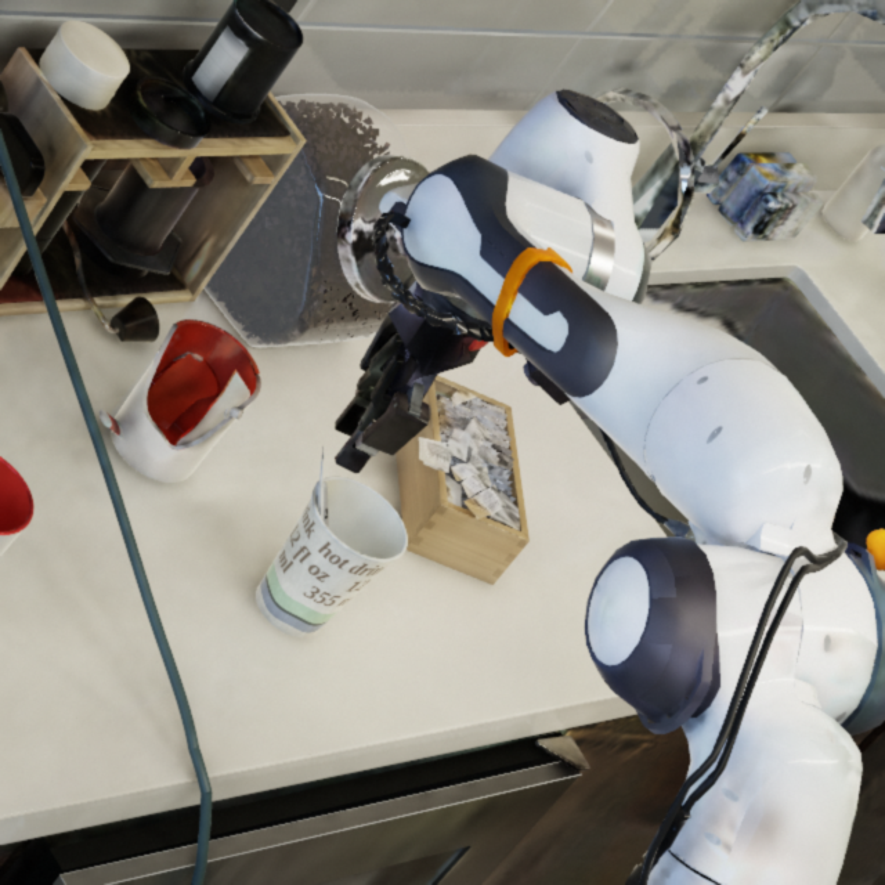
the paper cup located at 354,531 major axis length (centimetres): 13
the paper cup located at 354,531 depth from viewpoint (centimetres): 278
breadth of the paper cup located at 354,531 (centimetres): 7
